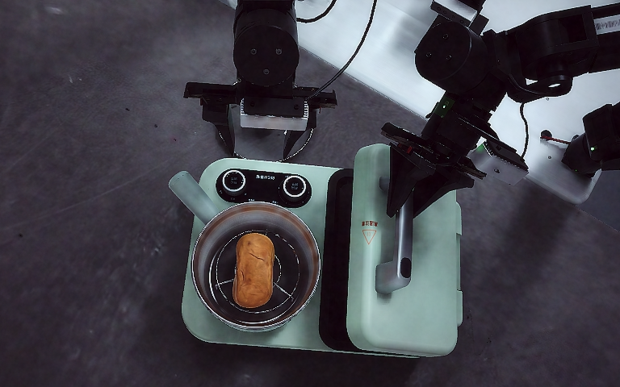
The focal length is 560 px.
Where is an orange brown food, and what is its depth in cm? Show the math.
Location: (247, 283)
Endpoints: (251, 307), (255, 233)
Apparent size = sqrt((255 - 251)^2 + (307 - 233)^2) = 74 px
Actual size: about 9.3 cm
Depth = focal length * actual size / apparent size = 560 * 9.3 / 74 = 70.4 cm
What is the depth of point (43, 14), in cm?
92.1
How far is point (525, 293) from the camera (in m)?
0.847
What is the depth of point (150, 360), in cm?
77.2
